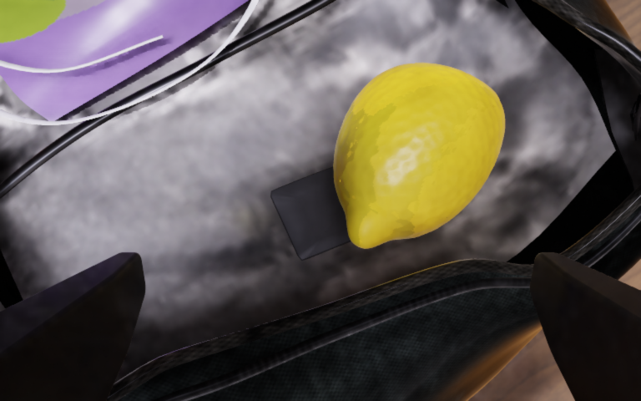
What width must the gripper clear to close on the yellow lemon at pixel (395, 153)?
6.5 cm
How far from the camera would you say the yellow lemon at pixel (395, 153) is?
17.7 cm
